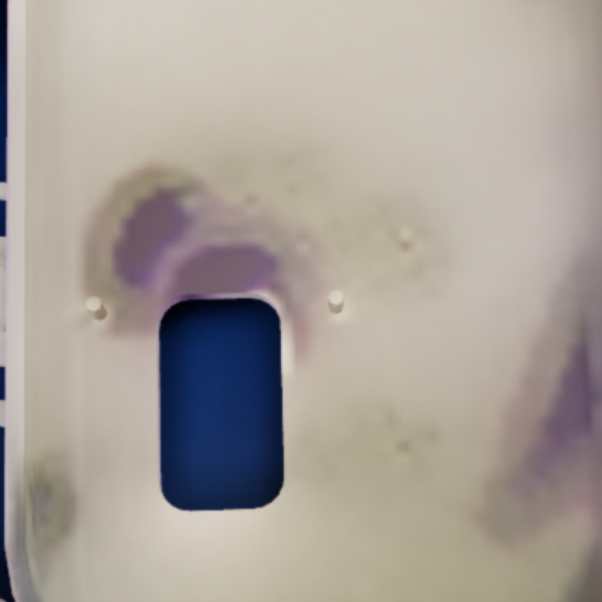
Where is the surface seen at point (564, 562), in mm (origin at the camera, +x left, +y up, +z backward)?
(-20, -20, -121)

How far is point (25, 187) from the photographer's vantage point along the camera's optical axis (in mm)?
123

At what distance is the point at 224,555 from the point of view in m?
0.123

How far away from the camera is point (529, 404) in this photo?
125 mm

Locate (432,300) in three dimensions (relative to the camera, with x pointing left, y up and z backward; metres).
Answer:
(-0.010, 0.000, -0.127)

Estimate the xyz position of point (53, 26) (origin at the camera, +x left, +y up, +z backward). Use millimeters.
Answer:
(19, 21, -132)

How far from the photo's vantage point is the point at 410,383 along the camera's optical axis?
12.5 cm

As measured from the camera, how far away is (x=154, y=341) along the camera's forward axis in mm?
127

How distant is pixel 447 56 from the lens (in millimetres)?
132

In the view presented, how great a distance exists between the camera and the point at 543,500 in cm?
12.3

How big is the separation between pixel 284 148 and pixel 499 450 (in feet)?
0.096

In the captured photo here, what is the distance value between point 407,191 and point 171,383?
2.5cm

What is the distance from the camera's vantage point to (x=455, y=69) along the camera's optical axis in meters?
0.132

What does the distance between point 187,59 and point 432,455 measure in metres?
0.037

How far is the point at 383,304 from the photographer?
0.416 feet
